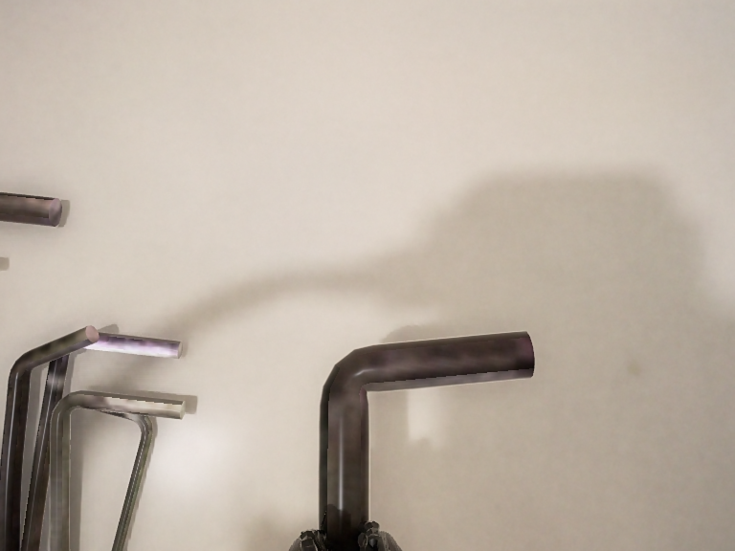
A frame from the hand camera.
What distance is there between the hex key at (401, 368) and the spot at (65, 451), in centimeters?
7.7cm
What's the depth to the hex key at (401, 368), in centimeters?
Depth: 9.5cm.
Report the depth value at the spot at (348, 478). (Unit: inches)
Close to 3.6in.
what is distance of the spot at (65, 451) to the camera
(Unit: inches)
Approximately 5.0in.
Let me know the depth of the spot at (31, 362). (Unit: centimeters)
The camera is 12.7cm from the spot at (31, 362).
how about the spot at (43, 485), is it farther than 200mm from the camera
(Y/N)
N
